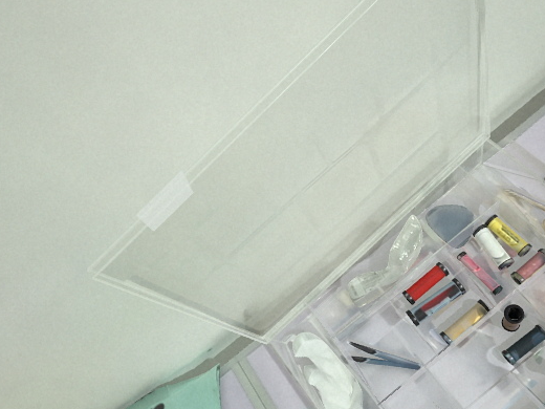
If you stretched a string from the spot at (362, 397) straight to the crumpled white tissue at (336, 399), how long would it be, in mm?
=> 38 mm.
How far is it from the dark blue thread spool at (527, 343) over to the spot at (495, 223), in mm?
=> 134 mm.
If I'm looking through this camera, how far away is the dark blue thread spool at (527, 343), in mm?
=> 422 mm.
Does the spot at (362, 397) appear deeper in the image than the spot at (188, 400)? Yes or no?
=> No.
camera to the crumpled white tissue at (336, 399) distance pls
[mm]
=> 450 mm.
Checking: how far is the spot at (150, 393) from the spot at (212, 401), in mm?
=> 92 mm.
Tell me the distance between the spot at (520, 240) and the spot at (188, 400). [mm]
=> 431 mm.
